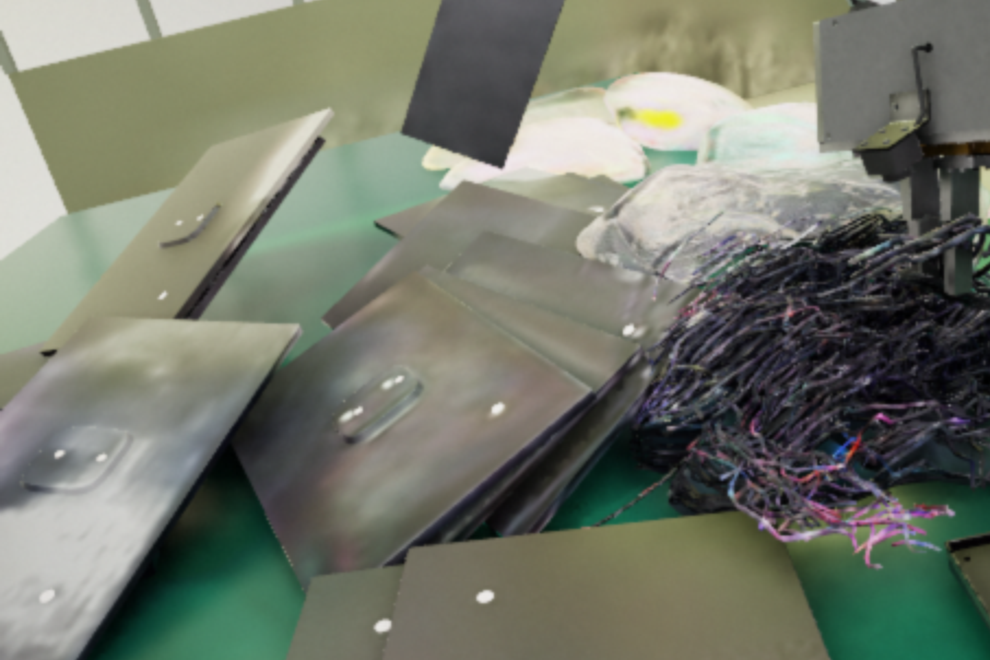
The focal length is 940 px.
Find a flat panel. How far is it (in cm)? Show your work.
Location: (477, 396)
Endpoints: (271, 525), (502, 330)
Size in pixels = sqrt((502 - 271)^2 + (525 - 330)^2) = 302 px
True size ≈ 24.8 cm
Depth = focal length * true size / size in pixels = 940 * 24.8 / 302 = 77.2 cm
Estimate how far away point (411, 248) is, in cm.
112.5
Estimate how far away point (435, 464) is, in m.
0.714
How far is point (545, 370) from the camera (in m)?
0.748
